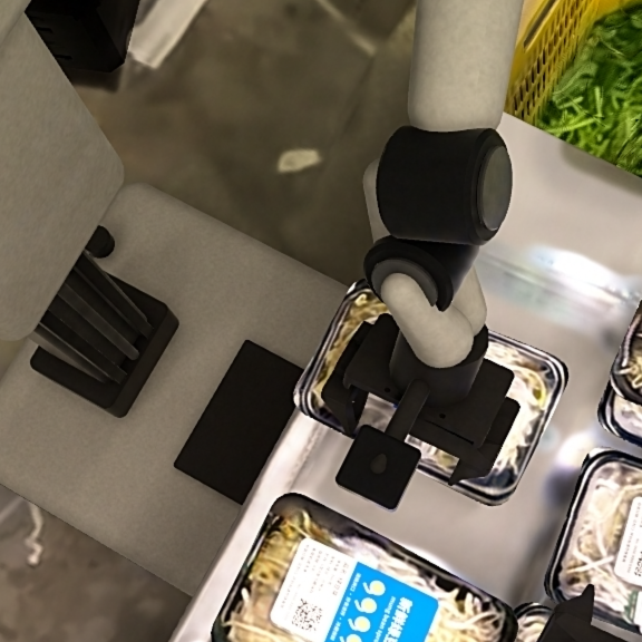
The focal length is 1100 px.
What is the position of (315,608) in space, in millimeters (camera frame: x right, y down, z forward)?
(-3, 191, 725)

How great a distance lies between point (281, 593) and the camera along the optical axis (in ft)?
2.397

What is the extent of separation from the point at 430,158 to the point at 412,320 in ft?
0.338

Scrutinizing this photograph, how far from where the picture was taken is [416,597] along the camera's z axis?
2.370ft

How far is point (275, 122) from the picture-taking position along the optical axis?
1.805 m

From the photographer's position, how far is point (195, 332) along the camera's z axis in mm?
1517

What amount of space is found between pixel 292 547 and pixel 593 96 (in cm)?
89.0

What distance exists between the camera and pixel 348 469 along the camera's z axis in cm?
67.8

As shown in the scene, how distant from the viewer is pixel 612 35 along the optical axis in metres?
1.461

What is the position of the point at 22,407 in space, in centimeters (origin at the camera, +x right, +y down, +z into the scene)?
(-41.0, 11.9, 151.1)

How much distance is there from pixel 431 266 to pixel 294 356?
2.844ft

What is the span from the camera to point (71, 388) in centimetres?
142.8

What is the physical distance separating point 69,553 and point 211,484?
33.6 centimetres

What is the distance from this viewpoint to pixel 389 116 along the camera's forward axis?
5.873 ft

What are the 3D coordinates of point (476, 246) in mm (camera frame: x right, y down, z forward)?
(94, -44, 671)

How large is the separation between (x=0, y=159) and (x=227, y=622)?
13.21 inches

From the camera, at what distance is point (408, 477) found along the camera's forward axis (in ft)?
2.215

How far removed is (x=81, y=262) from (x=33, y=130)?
44.3cm
